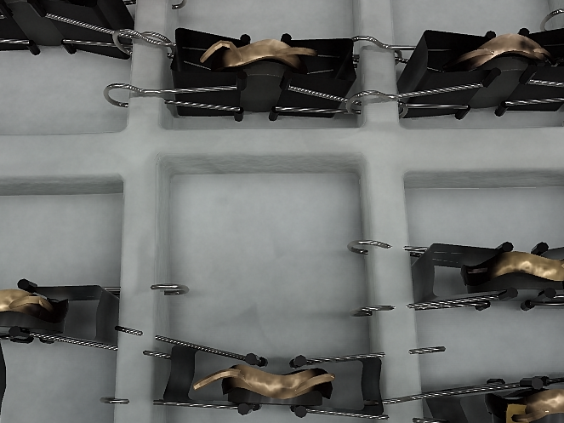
The spot at (24,402) appears at a camera distance of 25 centimetres.
As far as I can tell, the spot at (559,328) is 26 centimetres from the camera.
Seen from the camera, the spot at (384,44) lies at a depth of 27 centimetres.
The range from the camera to the spot at (530,137) is 26 centimetres.
The estimated distance from the spot at (530,137) to the spot at (559,328) is 9 centimetres.
Measured from the camera, the spot at (276,88) is 26 centimetres away.
From the lens, the spot at (464,205) is about 28 centimetres away.
